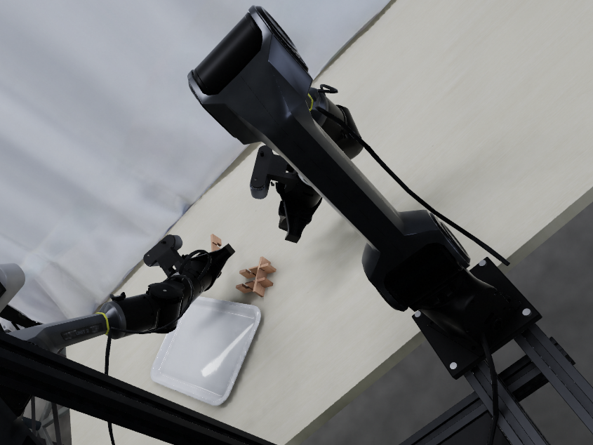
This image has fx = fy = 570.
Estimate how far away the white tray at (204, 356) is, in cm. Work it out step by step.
Physical span ≈ 19.4 cm
Opposite edges: (184, 394), (224, 300)
Span in the image = √((224 - 184)² + (394 - 300)²) = 102 px
Distance = focal length × physical span / span in the image = 570 × 19.4 / 102 = 108.4 cm
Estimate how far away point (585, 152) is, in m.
0.740
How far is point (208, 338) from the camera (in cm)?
110.2
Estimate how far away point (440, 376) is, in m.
1.585
